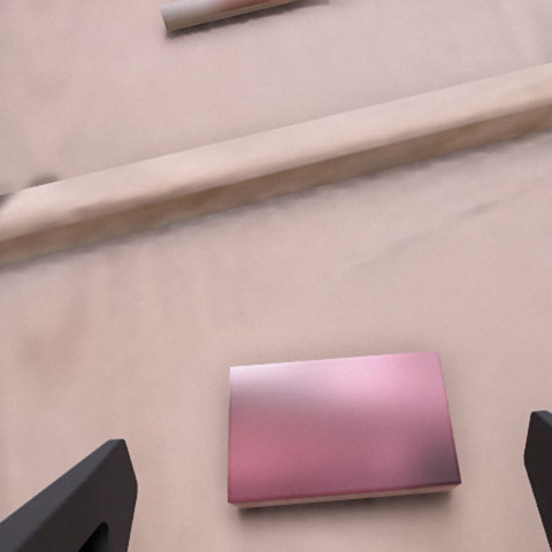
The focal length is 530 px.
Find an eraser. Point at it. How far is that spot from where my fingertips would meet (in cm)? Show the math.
Where the fingertips would meet: pixel (331, 447), depth ≈ 10.7 cm
Eraser: pixel (334, 422), depth ≈ 13.7 cm
Forward = object depth − fingertip depth = 13.7 − 10.7 = 3.0 cm
Right of the fingertips ≈ 0.1 cm
Down from the fingertips ≈ 0.3 cm
Total distance = √(forward² + right² + down²) = √(3.0² + 0.1² + 0.3²) = 3.0 cm
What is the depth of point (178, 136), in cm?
20.4
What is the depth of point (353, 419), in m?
0.138
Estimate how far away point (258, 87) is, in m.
0.215
